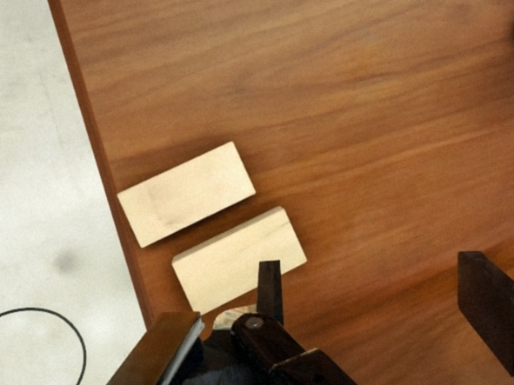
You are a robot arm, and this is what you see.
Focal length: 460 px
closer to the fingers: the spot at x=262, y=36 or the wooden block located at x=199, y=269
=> the wooden block located at x=199, y=269
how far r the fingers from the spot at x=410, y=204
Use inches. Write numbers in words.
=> four inches
